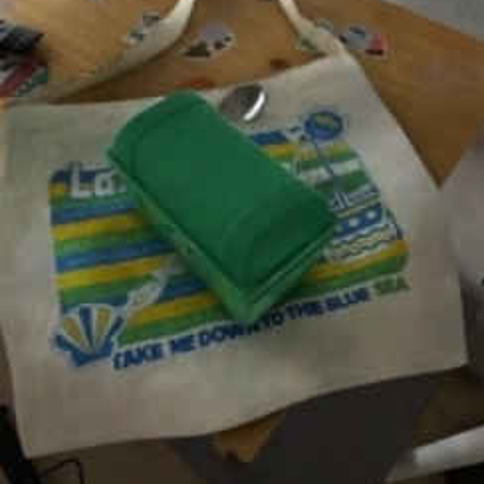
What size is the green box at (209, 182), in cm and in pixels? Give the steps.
Real size ≈ 14.6 cm
Opposite edges: (143, 110), (301, 280)
Apparent size = √((301 − 143)² + (280 − 110)²) = 232 px
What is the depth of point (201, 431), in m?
0.261
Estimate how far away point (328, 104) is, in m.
0.410
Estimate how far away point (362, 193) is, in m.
0.358
